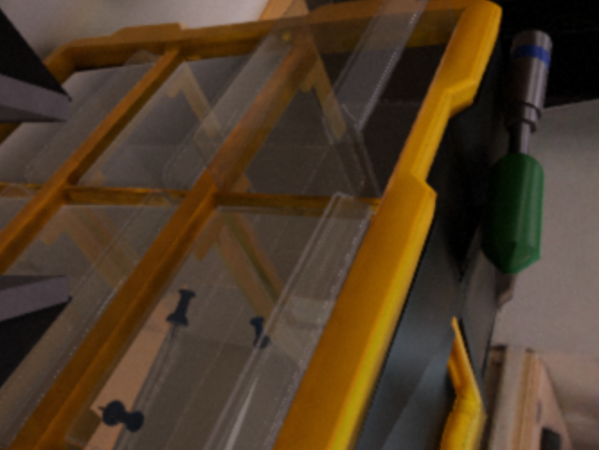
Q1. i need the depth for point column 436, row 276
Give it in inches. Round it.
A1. Around 10 in.

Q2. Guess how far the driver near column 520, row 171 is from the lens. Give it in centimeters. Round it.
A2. Estimated at 28 cm.

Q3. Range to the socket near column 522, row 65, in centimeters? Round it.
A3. Close to 31 cm.

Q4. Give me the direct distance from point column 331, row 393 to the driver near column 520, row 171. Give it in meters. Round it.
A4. 0.14 m or so.

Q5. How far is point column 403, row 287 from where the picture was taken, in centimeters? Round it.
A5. The depth is 22 cm.

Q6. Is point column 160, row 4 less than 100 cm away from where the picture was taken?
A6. yep

